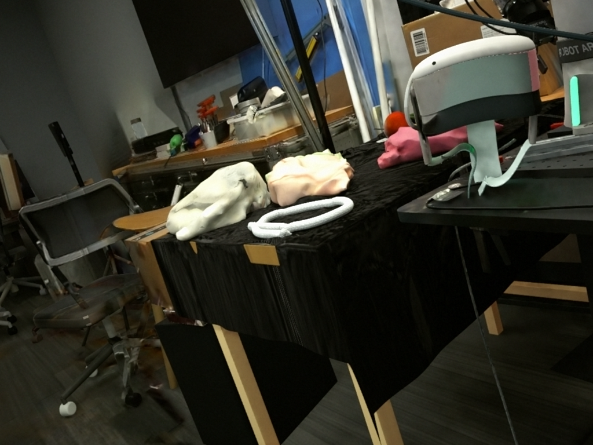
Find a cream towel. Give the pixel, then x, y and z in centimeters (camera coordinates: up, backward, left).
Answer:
[240, 191], at (6.6, -116.6, 12.1)

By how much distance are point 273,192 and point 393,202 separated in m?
0.35

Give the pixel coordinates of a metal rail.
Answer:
[269, 43]

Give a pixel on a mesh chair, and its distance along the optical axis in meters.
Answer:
(92,221), 2.427 meters

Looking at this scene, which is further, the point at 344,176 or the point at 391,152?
the point at 391,152

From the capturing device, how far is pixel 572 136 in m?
0.84

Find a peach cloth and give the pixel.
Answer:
[313,170]

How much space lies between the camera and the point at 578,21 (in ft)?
2.64

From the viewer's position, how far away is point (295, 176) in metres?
1.17

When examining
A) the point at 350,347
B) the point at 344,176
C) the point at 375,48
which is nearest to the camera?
the point at 350,347

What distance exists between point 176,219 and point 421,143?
62.5cm

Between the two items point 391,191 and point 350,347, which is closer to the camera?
point 350,347

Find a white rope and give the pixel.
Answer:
(266, 229)

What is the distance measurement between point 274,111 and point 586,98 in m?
1.54

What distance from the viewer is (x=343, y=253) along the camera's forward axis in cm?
85.7

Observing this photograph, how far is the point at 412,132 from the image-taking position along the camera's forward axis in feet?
3.94

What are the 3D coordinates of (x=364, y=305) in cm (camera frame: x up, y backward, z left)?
(-13.5, -88.4, -11.1)

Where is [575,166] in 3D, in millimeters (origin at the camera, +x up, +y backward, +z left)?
(81, -781, -401)

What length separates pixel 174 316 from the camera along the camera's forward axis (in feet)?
5.90

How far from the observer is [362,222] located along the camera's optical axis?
0.89 meters

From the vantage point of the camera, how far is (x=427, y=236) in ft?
3.25

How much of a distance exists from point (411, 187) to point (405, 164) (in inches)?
9.12
